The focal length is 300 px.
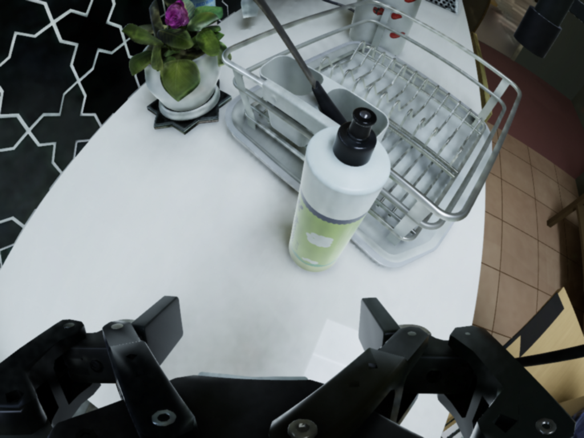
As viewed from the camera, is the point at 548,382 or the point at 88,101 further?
the point at 548,382

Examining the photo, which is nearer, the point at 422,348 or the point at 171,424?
the point at 171,424

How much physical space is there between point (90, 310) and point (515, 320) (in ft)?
5.803

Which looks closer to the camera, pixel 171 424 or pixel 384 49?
pixel 171 424

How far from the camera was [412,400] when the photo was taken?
0.266 ft

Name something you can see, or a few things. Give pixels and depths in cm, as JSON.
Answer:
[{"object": "bottle", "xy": [332, 226], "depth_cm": 23.2}, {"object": "potted plant", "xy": [189, 61], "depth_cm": 31.4}, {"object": "dish rack", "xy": [409, 222], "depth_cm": 29.4}, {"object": "star tile", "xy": [208, 117], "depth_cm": 43.0}, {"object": "serving spoon", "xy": [328, 106], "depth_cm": 27.5}]

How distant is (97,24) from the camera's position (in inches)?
12.15

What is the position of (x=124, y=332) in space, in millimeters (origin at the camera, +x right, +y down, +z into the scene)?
(-56, 38, 83)

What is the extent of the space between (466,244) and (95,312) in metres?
0.499

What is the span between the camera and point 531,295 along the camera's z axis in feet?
4.237

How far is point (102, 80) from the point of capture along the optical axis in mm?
378

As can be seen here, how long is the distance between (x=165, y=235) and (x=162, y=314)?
0.848 feet

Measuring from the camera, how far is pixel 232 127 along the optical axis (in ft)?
1.334

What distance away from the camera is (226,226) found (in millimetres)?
360

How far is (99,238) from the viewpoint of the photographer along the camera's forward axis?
33.5 centimetres

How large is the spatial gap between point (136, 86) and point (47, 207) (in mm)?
266

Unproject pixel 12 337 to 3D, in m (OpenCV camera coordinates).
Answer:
(-0.379, 0.161, 0.255)

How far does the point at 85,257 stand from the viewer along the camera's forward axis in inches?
12.66
